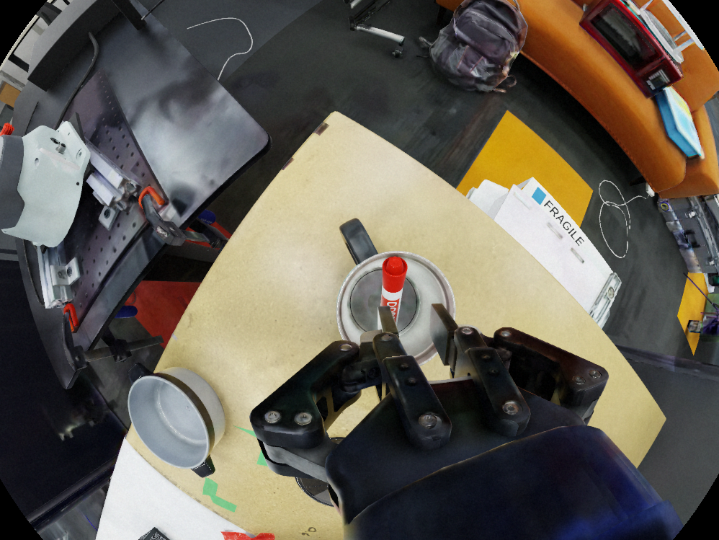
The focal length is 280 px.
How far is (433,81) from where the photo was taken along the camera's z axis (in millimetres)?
1079

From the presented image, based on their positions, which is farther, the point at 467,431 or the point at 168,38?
the point at 168,38

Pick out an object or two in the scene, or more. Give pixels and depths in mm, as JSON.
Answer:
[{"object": "grey pot", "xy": [193, 423], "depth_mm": 298}]

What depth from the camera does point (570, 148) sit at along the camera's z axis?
1.073 m

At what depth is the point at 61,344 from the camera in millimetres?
292

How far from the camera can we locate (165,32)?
32.7 centimetres

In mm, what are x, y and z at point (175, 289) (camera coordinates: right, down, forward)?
(-779, 81, 1031)

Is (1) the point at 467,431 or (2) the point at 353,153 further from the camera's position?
(2) the point at 353,153

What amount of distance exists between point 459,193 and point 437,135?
0.906 metres

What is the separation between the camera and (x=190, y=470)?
0.298m

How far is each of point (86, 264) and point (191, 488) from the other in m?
0.382

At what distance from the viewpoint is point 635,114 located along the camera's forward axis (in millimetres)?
679

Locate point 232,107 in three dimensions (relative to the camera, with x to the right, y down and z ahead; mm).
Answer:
(-171, -219, 315)

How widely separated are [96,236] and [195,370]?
25.8 cm

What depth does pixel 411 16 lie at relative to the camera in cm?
110.0

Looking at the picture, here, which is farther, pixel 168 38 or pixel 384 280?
pixel 168 38

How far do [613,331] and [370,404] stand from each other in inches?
59.03

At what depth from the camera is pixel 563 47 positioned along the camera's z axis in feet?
2.292
